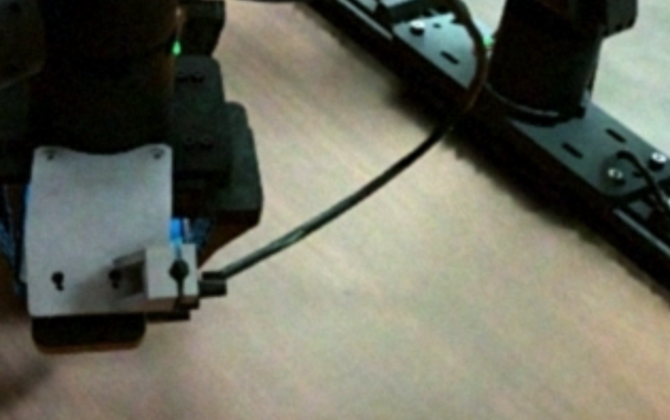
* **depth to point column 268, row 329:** 57.4cm.
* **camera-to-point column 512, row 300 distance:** 62.0cm.
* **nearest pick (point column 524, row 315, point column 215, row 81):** Point column 215, row 81.
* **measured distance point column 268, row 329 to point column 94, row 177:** 13.8cm.
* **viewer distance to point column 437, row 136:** 51.8cm.
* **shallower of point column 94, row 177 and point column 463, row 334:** Point column 94, row 177.
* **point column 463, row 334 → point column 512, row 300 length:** 4.3cm.
